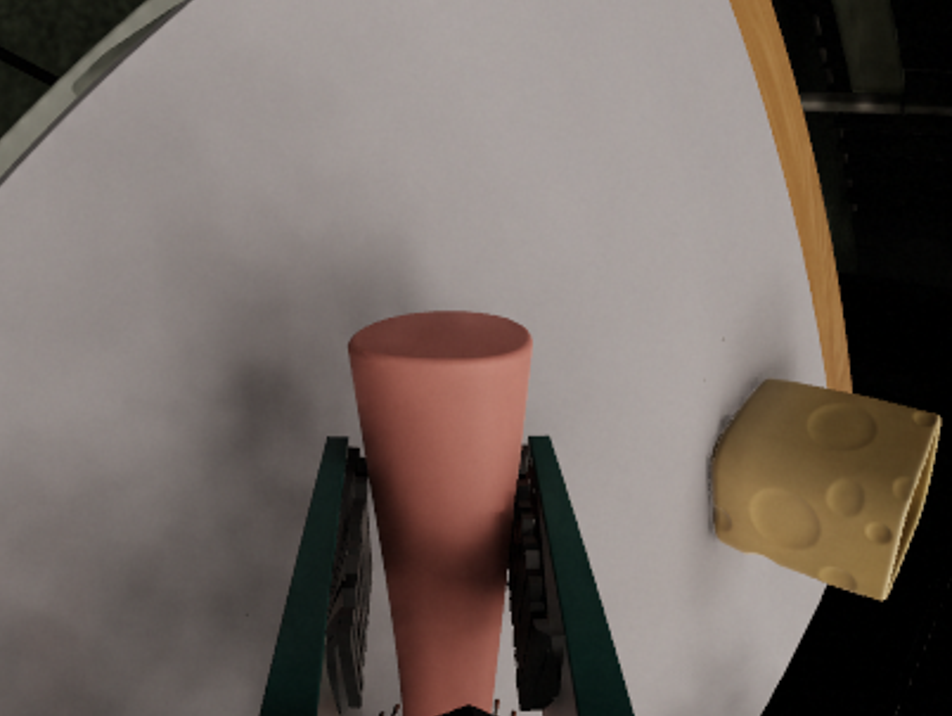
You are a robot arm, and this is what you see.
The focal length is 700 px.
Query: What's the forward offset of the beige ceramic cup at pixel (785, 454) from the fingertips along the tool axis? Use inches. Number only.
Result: 5.2
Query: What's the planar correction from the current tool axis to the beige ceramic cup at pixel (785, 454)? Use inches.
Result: right by 6.9, down by 4.6
